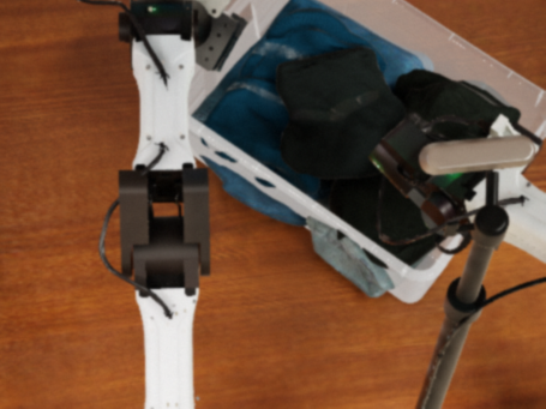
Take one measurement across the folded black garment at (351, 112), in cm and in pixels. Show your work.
Real size ~ 13.6 cm
Endpoints: (289, 116), (405, 109)
Apparent size = sqrt((405 - 289)**2 + (116 - 109)**2) = 116 px
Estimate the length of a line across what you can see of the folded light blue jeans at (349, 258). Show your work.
Real size ~ 11.8 cm
Endpoints: (307, 224), (387, 290)
Apparent size = sqrt((387 - 307)**2 + (290 - 224)**2) = 104 px
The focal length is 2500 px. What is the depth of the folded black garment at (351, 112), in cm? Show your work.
Depth = focal length * real size / apparent size = 2500 * 13.6 / 116 = 293.1 cm
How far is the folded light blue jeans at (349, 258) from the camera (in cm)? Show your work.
Depth = focal length * real size / apparent size = 2500 * 11.8 / 104 = 283.7 cm
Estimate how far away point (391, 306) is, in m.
2.857
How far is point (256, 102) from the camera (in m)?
2.839
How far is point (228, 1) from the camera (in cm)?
277.6
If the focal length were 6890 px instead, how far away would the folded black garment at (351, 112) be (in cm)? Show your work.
Depth = focal length * real size / apparent size = 6890 * 13.6 / 116 = 807.8 cm
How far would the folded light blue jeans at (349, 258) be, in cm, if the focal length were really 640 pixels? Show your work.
Depth = focal length * real size / apparent size = 640 * 11.8 / 104 = 72.6 cm
